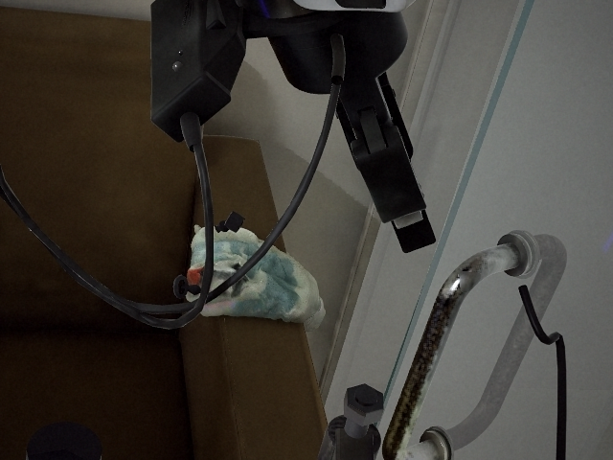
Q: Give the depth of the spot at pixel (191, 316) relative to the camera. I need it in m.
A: 0.55m
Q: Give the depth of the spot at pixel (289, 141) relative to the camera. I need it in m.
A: 1.76m
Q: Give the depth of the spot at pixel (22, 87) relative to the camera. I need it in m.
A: 1.45m
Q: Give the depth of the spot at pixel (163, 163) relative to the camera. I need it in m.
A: 1.53m
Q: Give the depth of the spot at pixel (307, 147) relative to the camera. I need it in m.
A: 1.77m
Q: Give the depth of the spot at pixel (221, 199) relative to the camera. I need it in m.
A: 1.52m
